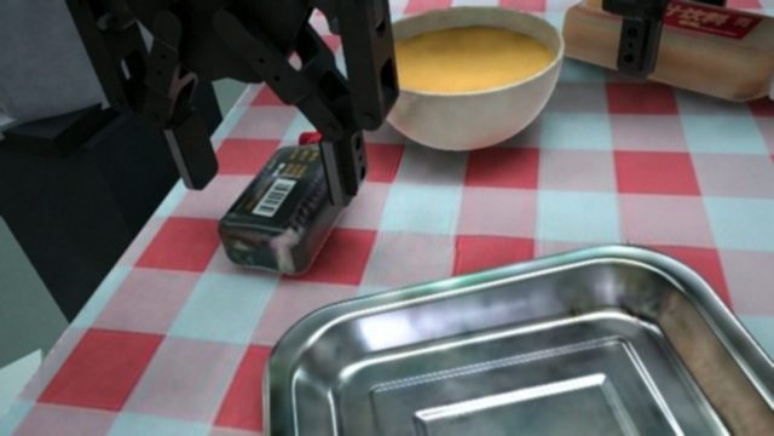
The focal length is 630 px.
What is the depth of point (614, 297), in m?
0.27
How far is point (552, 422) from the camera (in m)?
0.23
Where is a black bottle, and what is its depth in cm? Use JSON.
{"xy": [269, 221], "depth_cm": 29.7}
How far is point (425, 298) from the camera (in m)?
0.27
